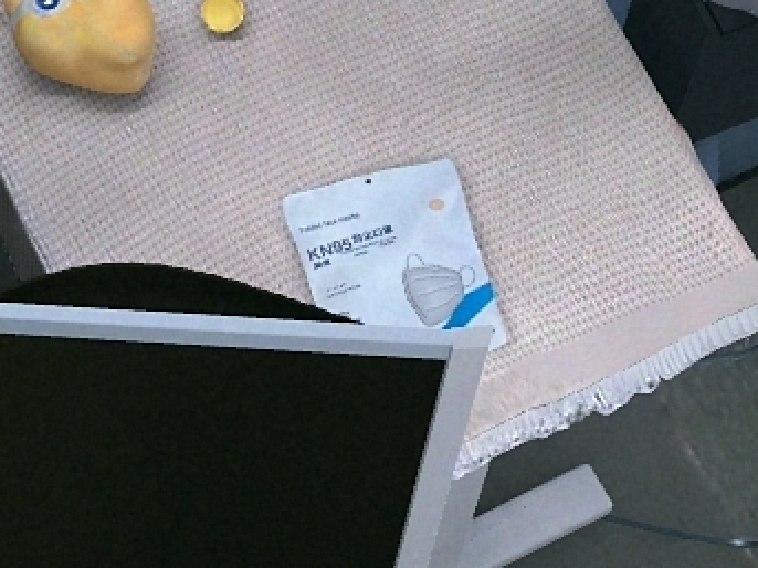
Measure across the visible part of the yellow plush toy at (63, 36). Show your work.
Physical size ≈ 15.4 cm
Opposite edges: (13, 36), (154, 36)
Size in pixels = 154 - 13 = 141 px
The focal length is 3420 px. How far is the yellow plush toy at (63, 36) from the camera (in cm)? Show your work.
Distance = focal length · physical size / size in pixels = 3420 · 15.4 / 141 = 373.5 cm
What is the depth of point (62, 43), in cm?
372.9
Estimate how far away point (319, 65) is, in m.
3.84
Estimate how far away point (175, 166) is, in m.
3.77
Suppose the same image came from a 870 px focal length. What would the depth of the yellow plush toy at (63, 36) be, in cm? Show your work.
Distance = focal length · physical size / size in pixels = 870 · 15.4 / 141 = 95.0 cm
